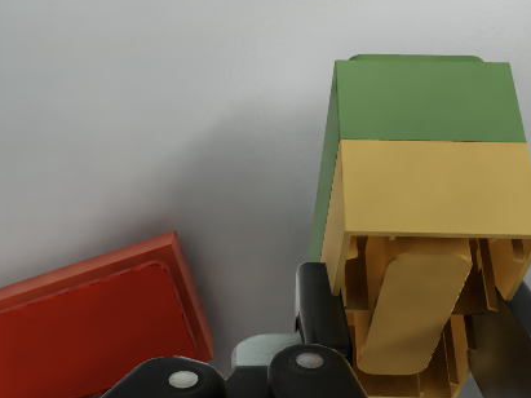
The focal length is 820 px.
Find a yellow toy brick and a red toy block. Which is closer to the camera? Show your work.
Yellow toy brick: at (429, 215), depth ≈ 13.1 cm
Red toy block: at (83, 310), depth ≈ 20.1 cm
Depths: 13.1 < 20.1
Closer to the camera: yellow toy brick
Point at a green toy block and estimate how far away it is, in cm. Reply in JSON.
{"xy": [366, 82], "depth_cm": 14.7}
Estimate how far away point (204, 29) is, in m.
0.209
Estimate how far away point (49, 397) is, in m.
0.206
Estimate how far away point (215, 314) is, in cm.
22.6
